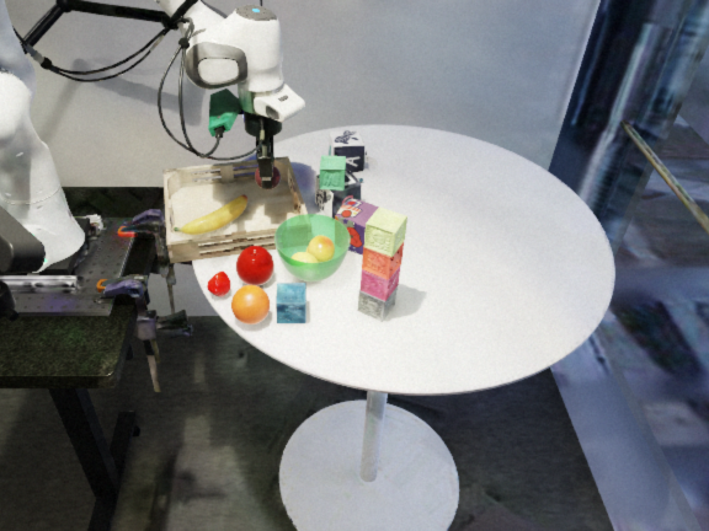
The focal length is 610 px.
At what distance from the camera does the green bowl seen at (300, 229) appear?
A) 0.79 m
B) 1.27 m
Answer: B
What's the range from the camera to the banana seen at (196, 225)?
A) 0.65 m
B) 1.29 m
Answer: B
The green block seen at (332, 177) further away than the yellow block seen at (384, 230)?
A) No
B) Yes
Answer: B
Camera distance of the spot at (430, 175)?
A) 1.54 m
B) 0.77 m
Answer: A
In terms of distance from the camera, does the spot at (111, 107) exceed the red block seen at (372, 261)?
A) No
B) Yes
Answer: B
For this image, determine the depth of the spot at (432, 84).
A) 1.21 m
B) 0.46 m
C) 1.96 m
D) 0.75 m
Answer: C
